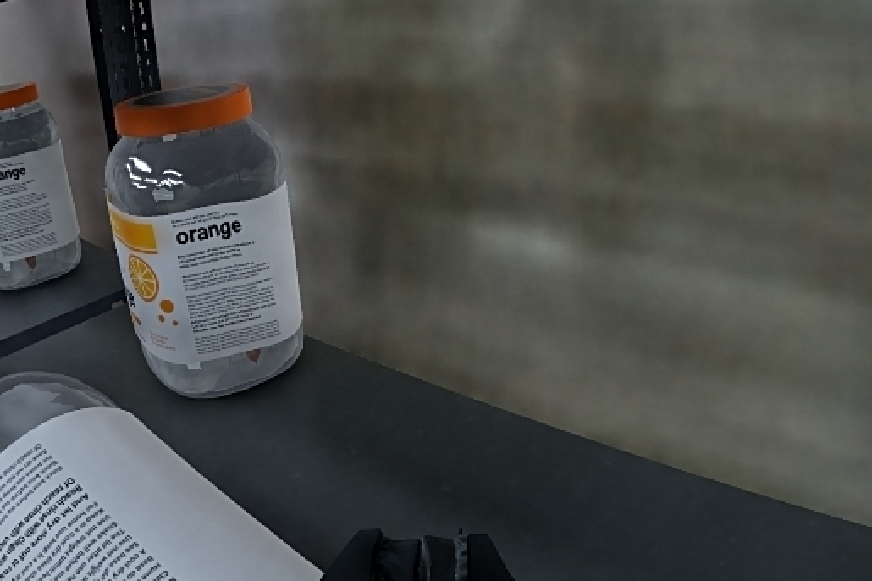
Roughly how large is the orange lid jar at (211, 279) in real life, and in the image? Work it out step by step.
Actual size ≈ 24.3 cm
Edge pixels: (179, 88), (230, 393)
Size in pixels = √((230 − 179)² + (393 − 88)²) = 309 px
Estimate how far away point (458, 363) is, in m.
1.055
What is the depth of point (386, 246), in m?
1.081
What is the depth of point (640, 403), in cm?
85.0
